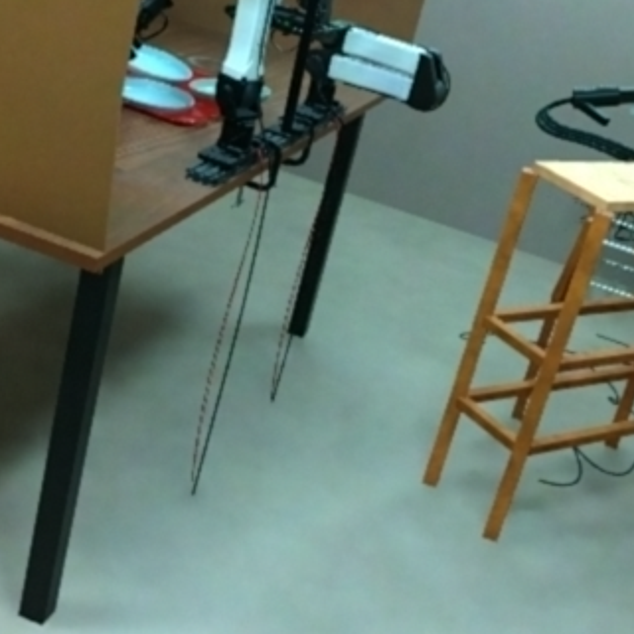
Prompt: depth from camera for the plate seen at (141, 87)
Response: 267 cm

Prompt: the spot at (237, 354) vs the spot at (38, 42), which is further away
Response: The spot at (237, 354)

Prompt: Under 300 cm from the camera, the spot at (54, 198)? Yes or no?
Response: Yes

